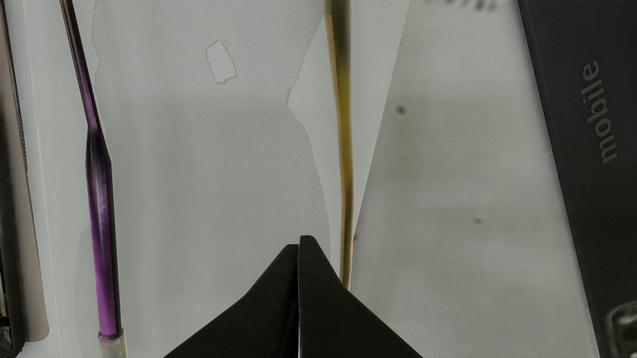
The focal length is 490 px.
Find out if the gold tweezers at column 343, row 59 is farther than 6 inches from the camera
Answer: No.
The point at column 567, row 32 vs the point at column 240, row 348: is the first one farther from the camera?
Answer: Yes.
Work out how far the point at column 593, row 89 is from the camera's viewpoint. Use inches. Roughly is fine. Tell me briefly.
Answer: It's about 5 inches away.
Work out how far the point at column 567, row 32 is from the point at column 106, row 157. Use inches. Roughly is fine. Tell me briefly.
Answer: approx 5 inches
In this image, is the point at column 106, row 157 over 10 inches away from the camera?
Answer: No.
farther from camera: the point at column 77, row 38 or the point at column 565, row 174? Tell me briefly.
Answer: Farther: the point at column 565, row 174
